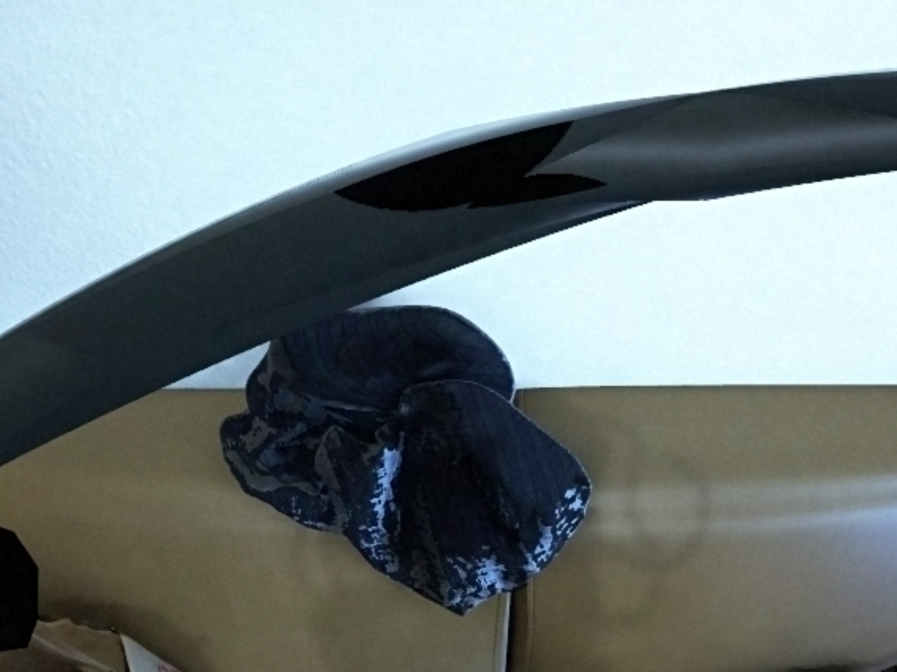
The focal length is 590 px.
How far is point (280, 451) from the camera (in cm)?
40.6
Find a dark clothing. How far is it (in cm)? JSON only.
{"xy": [467, 505], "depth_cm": 37.1}
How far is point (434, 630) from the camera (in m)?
0.47
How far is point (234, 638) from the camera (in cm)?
47.1
